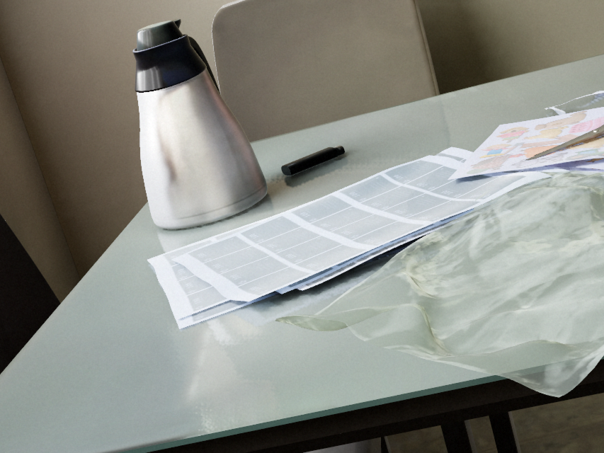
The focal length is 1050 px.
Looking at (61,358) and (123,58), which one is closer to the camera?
(61,358)

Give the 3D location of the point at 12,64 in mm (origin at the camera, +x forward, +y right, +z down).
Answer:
(2030, -555, -310)

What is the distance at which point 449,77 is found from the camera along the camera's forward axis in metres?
2.02

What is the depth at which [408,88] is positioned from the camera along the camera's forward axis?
1.77m

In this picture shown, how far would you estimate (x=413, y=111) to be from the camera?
55.30 inches

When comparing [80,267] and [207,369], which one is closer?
[207,369]

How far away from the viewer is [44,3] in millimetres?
1995

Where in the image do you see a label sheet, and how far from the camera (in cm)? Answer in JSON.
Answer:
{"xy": [281, 238], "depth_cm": 98.9}

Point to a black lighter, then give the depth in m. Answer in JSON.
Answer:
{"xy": [294, 168], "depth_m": 1.235}

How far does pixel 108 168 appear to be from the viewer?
2086 mm

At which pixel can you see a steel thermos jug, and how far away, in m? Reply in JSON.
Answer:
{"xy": [186, 161], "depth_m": 1.121}

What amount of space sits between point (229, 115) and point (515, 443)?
3.284ft

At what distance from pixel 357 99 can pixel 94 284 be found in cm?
86.6

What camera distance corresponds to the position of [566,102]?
48.05 inches

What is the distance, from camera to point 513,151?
1.04 m

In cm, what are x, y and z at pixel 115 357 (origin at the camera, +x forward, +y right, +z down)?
(83.0, -14.6, 10.3)

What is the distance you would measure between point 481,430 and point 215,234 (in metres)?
1.18

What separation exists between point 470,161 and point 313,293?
27.6 cm

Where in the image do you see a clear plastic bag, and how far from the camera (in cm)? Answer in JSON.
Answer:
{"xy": [451, 300], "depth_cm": 72.2}

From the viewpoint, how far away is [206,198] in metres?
1.13

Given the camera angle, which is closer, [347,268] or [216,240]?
[347,268]
